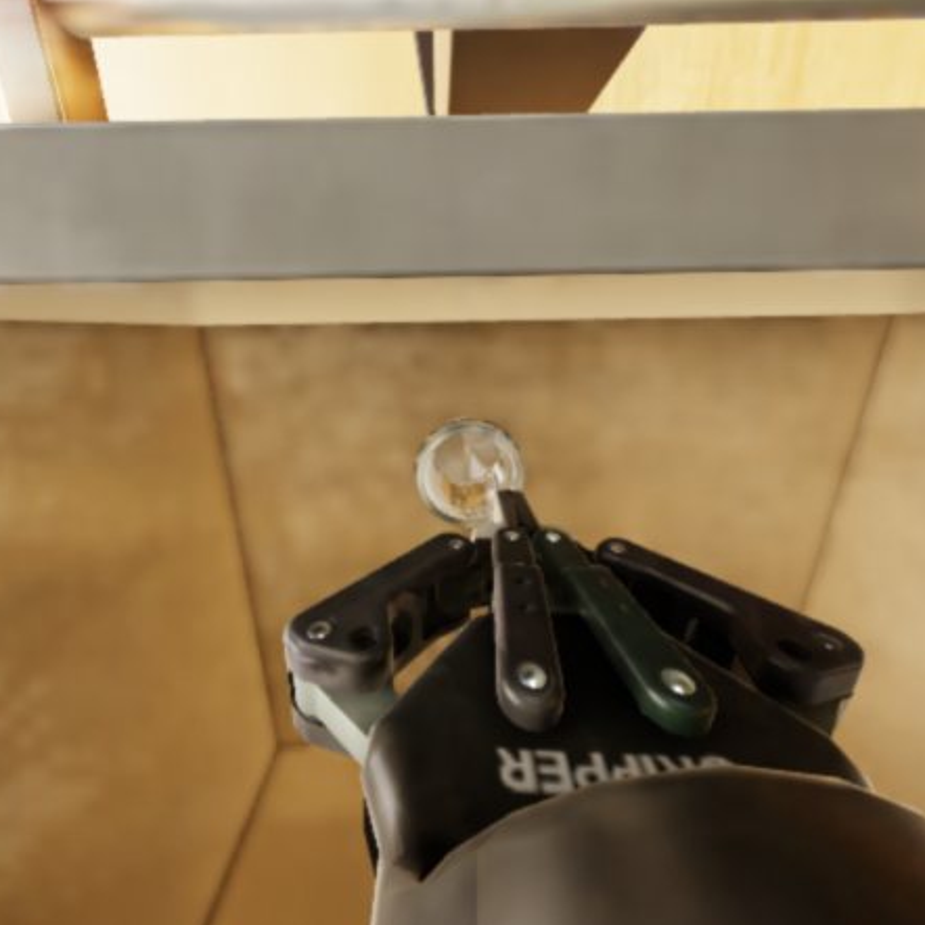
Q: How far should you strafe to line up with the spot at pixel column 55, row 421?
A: Left by 23.7 cm
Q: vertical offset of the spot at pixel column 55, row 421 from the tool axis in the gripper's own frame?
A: Up by 2.8 cm
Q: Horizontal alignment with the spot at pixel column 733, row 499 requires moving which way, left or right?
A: Right
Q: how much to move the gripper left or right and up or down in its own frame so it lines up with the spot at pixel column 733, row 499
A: Right by 25.9 cm, down by 8.4 cm
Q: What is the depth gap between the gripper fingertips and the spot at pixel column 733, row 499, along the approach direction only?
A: About 19.5 cm
